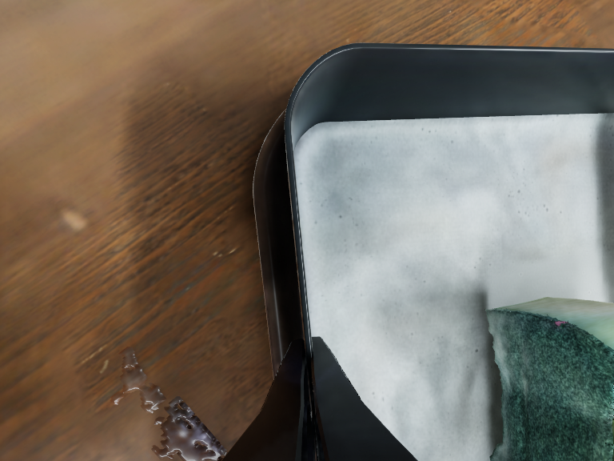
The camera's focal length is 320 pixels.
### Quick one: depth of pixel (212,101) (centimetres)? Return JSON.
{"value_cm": 12.8}

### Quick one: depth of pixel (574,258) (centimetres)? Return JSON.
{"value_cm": 14.5}

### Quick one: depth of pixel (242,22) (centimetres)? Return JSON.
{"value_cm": 13.1}

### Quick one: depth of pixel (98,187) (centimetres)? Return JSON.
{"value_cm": 12.0}

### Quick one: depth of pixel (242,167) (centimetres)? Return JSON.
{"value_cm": 13.0}

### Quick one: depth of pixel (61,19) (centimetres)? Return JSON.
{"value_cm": 11.8}

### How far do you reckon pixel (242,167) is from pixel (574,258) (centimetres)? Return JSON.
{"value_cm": 15.4}

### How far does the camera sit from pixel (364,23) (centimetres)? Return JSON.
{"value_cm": 14.1}

